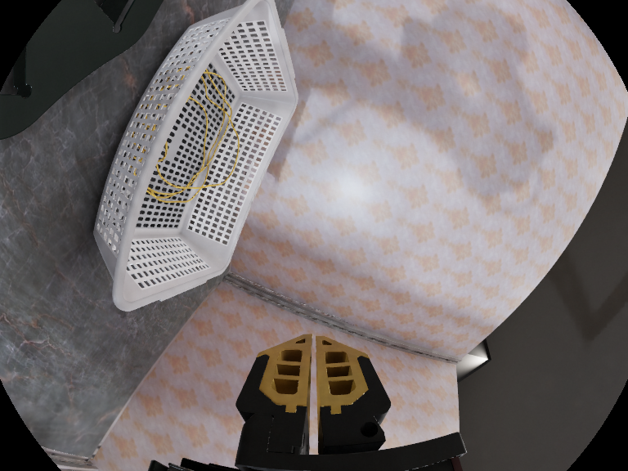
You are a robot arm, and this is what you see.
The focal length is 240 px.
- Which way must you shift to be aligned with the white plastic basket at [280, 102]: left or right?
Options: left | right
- left
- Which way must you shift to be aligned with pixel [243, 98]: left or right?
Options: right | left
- left
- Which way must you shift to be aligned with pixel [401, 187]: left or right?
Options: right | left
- right
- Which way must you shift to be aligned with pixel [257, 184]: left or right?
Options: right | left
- left
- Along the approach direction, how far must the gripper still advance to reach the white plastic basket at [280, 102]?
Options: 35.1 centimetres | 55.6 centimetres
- 35.1 centimetres
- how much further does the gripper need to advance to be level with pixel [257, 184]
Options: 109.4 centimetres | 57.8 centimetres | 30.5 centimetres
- 30.5 centimetres
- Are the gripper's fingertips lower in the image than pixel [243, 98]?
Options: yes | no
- yes
